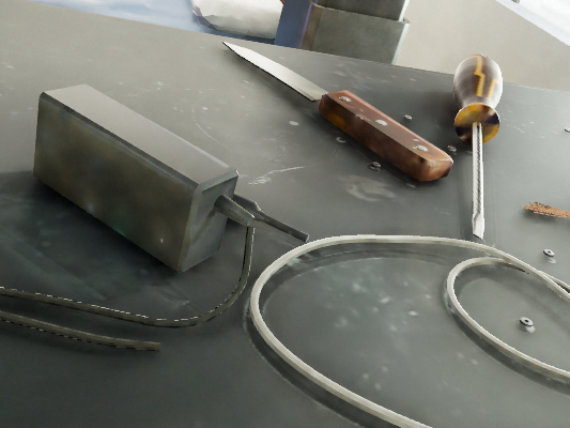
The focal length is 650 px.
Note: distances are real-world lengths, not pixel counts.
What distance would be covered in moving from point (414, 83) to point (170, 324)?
38.7cm

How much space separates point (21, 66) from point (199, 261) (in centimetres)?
20.6

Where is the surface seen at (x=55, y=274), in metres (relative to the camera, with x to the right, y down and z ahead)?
(-0.088, 0.023, 0.247)

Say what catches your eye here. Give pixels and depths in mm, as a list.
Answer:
- black power adapter (179, 214): 254 mm
- white cable (289, 356): 236 mm
- brown handled knife (388, 146): 415 mm
- thin dark cord (125, 318): 232 mm

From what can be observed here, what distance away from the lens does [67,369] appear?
20.9 cm

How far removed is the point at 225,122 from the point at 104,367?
8.74 inches

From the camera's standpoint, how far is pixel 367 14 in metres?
0.894

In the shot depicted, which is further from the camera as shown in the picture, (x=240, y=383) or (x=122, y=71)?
(x=122, y=71)

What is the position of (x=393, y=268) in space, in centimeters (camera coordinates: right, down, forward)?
(5.2, 2.6, 31.6)

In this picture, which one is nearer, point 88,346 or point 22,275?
point 88,346

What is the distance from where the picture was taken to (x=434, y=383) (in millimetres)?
250

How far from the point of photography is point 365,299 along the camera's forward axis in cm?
28.7

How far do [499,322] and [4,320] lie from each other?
20.9cm

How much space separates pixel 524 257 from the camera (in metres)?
0.359

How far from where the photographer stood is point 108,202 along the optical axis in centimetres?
27.4

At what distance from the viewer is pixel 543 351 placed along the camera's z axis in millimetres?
287

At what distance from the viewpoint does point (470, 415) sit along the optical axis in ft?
0.785

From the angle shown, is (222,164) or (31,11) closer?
(222,164)
